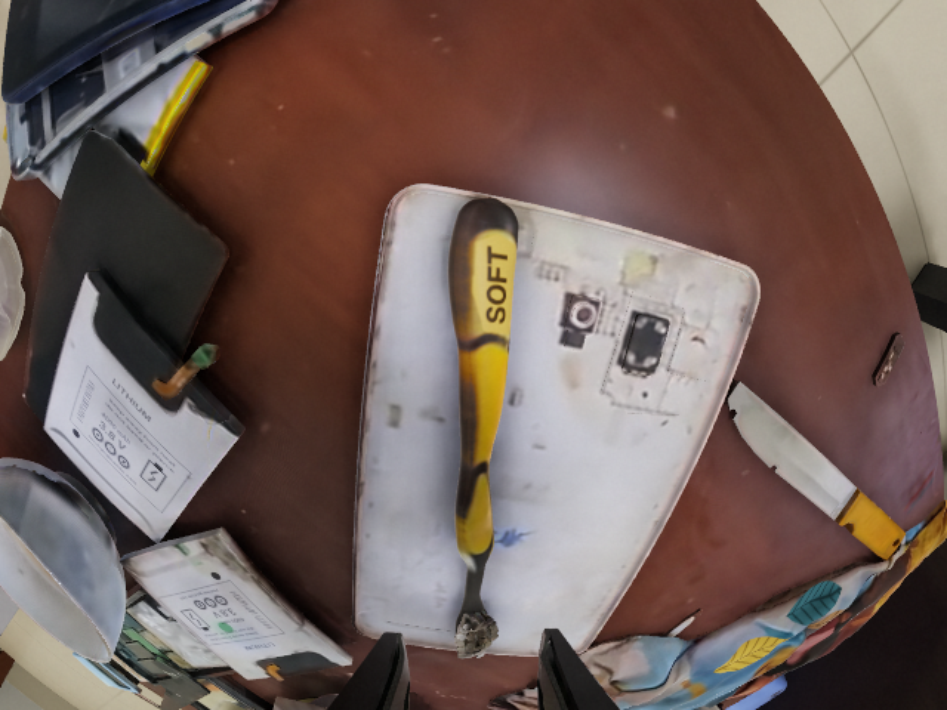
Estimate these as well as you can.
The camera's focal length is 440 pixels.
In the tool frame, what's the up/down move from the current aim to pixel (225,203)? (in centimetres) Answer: up: 10.5 centimetres
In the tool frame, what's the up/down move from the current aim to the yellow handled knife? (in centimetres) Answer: up: 2.5 centimetres
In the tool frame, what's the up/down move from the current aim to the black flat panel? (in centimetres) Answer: up: 9.2 centimetres
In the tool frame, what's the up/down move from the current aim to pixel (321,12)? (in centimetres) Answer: up: 15.6 centimetres
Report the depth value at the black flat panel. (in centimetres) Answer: 10.0 centimetres
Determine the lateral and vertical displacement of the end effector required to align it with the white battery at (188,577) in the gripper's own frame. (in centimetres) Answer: left: 11.9 centimetres / down: 3.4 centimetres
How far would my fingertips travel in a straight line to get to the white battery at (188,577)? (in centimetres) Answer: 13.2 centimetres
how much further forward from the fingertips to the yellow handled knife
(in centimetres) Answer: 5.0 centimetres
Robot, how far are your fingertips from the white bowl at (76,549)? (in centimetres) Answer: 15.6 centimetres
